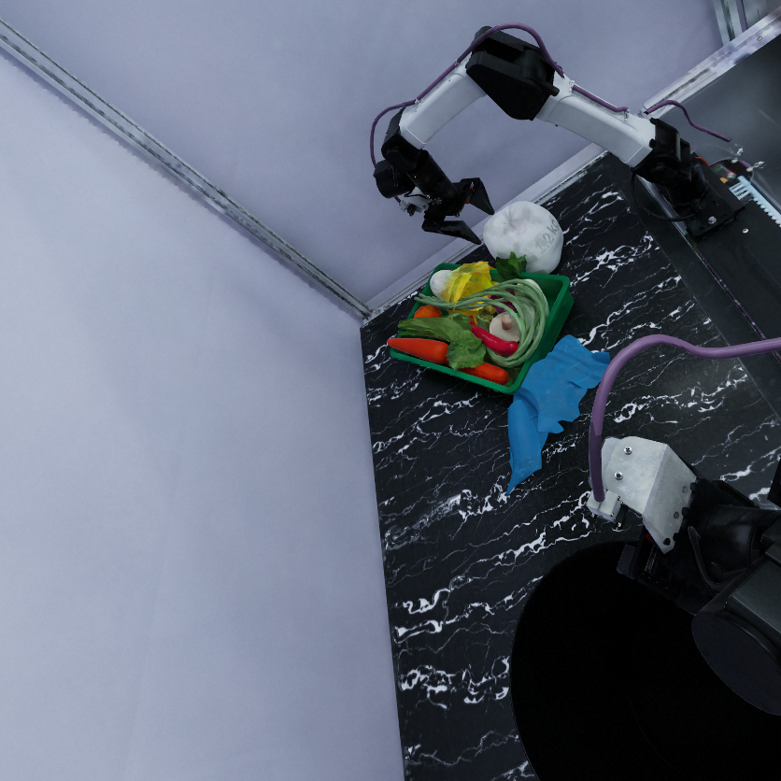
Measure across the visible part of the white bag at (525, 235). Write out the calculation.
Real size: about 15.9 cm
Opposite edges: (488, 220), (561, 250)
Size in the image = sqrt((561 - 488)^2 + (250 - 220)^2) = 79 px
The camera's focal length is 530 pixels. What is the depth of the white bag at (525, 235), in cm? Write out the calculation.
Depth = focal length * real size / size in the image = 530 * 15.9 / 79 = 106.7 cm
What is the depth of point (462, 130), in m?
1.150
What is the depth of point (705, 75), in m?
1.107
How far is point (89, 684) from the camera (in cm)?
54.1
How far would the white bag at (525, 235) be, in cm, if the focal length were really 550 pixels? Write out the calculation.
Depth = focal length * real size / size in the image = 550 * 15.9 / 79 = 110.7 cm
